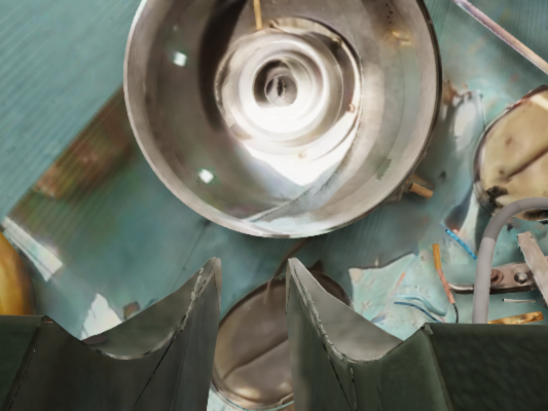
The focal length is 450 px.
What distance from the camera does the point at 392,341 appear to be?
7.8cm

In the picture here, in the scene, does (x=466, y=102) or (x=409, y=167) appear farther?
(x=466, y=102)

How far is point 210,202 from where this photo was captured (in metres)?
0.212

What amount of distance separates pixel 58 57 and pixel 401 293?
20.4 cm

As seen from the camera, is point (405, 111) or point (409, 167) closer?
point (409, 167)

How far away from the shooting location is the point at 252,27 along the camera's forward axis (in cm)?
21.1

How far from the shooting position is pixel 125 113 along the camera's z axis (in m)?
0.215

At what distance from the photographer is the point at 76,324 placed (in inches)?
8.73

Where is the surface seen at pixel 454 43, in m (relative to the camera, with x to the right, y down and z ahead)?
(0.087, -0.078, 0.217)

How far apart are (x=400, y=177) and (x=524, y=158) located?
76mm

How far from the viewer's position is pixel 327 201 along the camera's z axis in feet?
0.713

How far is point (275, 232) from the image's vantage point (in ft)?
0.634

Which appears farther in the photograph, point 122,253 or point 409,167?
point 122,253

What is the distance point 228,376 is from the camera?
228 mm

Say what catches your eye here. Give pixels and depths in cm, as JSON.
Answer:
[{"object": "grey cable", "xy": [502, 216], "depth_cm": 20.4}]

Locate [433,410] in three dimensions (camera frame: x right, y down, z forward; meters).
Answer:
(0.012, 0.015, 0.033)

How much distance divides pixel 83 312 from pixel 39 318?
0.675 ft

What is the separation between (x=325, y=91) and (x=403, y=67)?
0.138 feet
